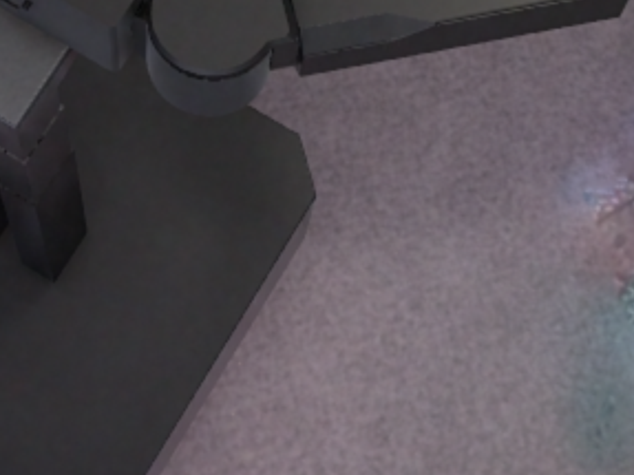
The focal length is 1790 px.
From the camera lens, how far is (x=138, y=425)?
227.2cm

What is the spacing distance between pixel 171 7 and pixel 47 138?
30.7cm

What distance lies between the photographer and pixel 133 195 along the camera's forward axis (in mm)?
2352

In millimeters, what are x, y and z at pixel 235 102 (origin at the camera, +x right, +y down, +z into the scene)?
(-77, -127, 1682)

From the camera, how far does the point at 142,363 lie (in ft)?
7.525

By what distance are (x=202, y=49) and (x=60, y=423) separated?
80.2 centimetres

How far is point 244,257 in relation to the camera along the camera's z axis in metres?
2.341

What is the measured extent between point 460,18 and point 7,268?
0.878 meters

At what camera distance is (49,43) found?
5.646ft

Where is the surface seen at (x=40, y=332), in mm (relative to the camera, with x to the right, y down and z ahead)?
(-355, 122, 2293)

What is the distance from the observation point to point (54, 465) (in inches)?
88.60

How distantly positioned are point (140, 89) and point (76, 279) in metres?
0.275

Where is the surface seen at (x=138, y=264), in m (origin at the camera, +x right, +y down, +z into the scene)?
(-0.233, 0.035, 2.328)

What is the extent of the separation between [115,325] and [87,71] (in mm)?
352

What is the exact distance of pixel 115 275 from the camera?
2321 mm

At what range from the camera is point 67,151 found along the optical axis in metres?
1.983

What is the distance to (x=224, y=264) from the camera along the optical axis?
2.337 meters
